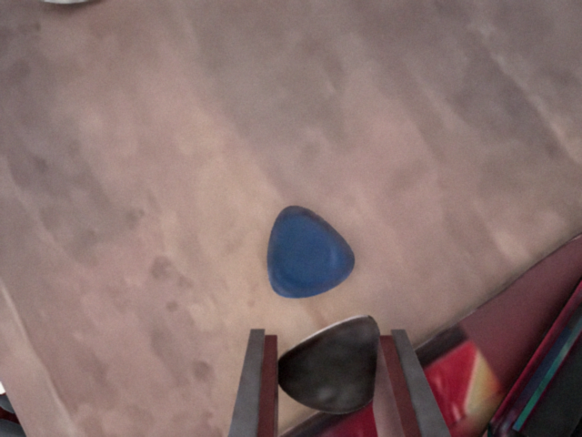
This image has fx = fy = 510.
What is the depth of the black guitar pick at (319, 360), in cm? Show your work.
Real size ≈ 2.4 cm
Edge pixels: (279, 357), (376, 366)
Apparent size = √((376 − 279)² + (366 − 357)²) = 97 px
Distance from the camera = focal length × real size / apparent size = 510 × 2.4 / 97 = 12.6 cm
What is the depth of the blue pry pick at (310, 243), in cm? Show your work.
Real size ≈ 2.9 cm
Edge pixels: (310, 210), (310, 296)
Apparent size = 296 − 210 = 86 px
Distance from the camera = focal length × real size / apparent size = 510 × 2.9 / 86 = 17.2 cm
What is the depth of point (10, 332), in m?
0.171
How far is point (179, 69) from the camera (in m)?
0.186
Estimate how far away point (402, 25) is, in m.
0.189
